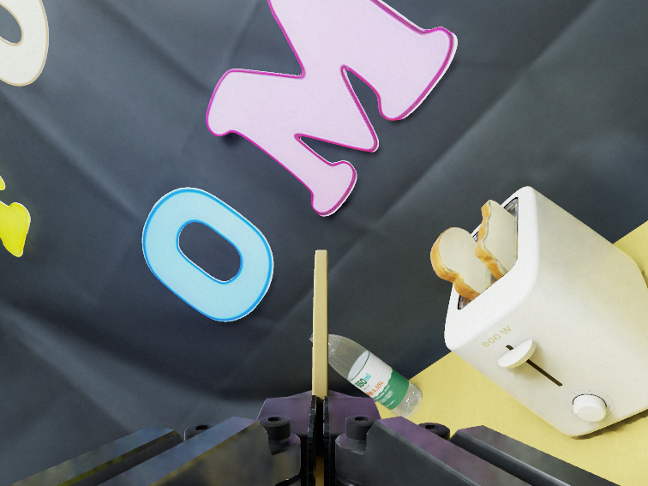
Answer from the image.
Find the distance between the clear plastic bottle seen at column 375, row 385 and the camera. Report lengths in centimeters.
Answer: 76.1
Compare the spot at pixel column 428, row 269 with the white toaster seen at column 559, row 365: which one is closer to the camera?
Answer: white toaster seen at column 559, row 365
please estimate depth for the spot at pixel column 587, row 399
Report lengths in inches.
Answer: 15.5
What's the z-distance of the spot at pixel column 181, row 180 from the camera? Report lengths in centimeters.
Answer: 88.5
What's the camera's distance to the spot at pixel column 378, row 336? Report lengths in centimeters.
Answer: 96.0
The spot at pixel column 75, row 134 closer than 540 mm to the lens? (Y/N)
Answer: N.
